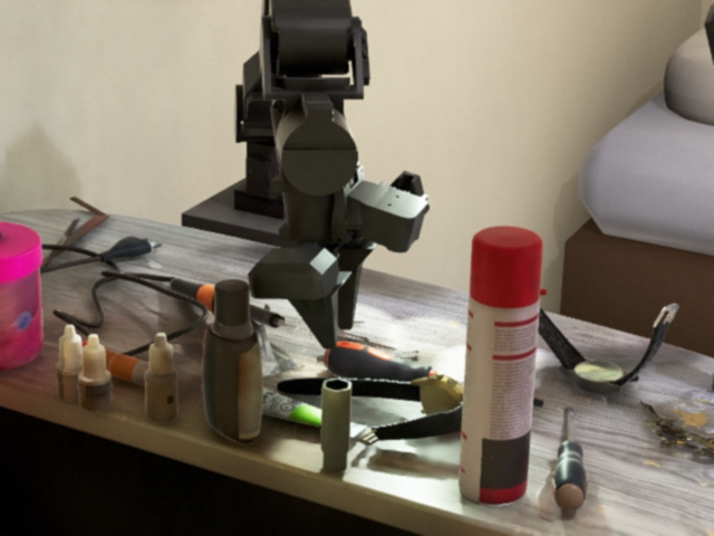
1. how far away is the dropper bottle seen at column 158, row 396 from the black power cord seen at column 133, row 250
Estimated: 34 centimetres.
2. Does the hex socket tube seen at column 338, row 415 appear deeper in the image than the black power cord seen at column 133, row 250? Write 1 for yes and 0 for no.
0
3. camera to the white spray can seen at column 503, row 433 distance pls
About 127 centimetres.
